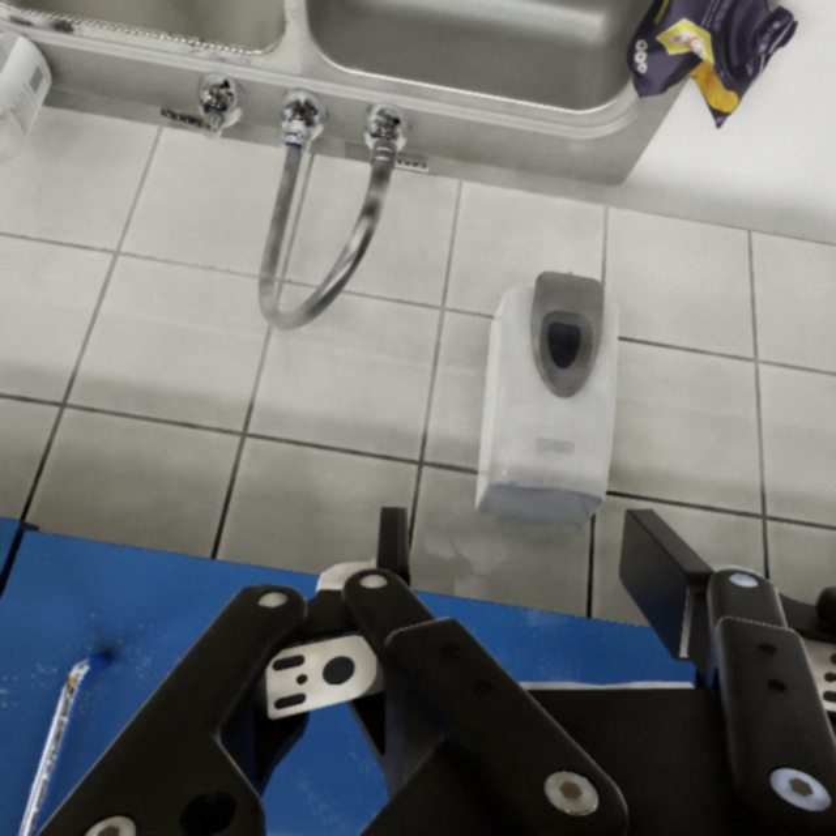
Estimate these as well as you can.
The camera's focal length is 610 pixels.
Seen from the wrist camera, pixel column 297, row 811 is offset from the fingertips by 3 in left.
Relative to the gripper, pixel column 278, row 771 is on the left.
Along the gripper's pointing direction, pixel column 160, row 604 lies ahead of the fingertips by 4 in.
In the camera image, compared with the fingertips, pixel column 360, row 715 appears lower.
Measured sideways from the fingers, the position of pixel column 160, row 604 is 6 in left.
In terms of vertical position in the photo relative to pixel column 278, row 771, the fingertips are further up.
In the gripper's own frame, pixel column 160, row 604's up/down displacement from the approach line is 3 in down.
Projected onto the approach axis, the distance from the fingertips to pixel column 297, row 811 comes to 2 in.
